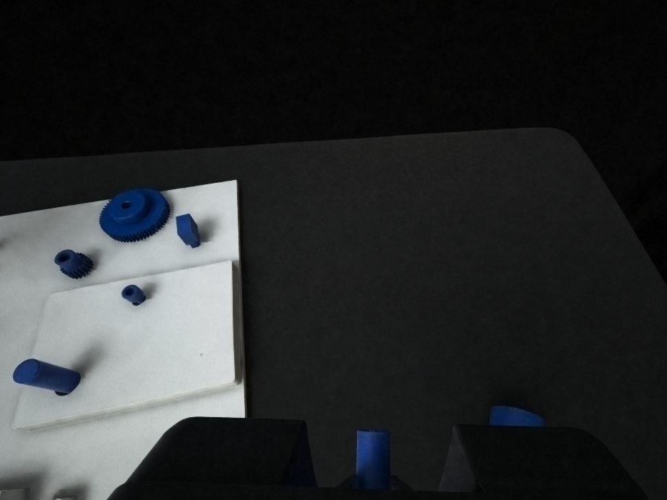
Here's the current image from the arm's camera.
what in-plane offset gets the end effector aligned with the small blue gear at (80, 261) in the wrist cam view
Use a full sentence. To center the small blue gear at (80, 261) on the tool axis, the gripper moves 26.0 centimetres to the left and 4.9 centimetres up.
Robot self-check: advance 40 centimetres in gripper direction; still short of the small blue gear at (80, 261)? Yes or no? no
